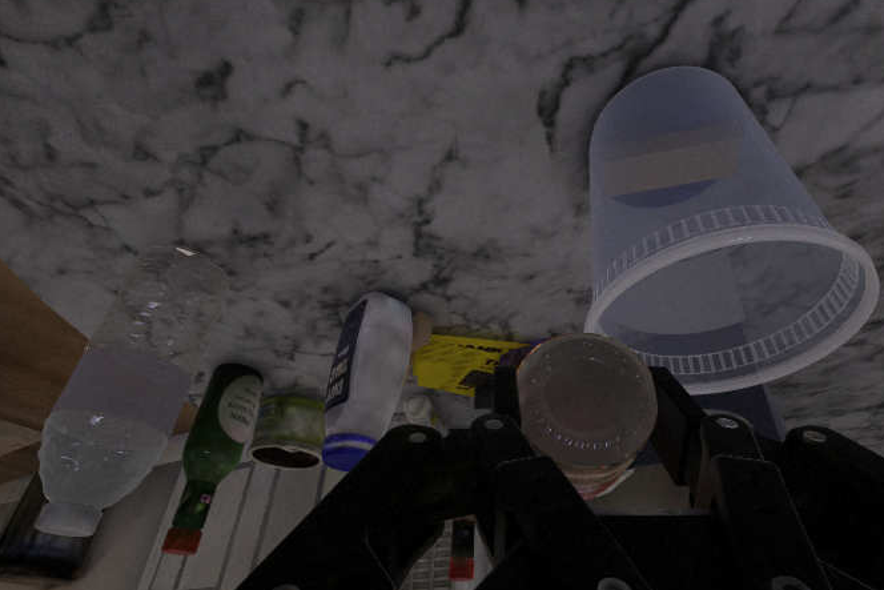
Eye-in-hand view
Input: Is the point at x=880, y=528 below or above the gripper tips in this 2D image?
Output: below
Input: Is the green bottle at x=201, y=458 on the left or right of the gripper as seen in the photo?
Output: left
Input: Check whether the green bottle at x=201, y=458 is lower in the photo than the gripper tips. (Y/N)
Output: Y
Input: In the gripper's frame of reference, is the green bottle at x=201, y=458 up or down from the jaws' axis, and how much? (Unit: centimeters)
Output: 17.9 cm down
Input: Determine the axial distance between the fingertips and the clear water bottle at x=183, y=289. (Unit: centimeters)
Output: around 19.1 cm
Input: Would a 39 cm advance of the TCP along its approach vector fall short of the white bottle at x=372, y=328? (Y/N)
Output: N
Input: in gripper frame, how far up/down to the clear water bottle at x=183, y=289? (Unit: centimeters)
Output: 1.1 cm down
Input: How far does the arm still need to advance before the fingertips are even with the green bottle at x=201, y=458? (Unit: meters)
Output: around 0.239 m
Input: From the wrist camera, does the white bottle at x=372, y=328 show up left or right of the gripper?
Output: left
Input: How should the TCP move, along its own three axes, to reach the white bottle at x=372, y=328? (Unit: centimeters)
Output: 11.7 cm left, 4.6 cm down and 20.7 cm forward
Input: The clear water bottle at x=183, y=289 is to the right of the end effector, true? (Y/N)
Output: N
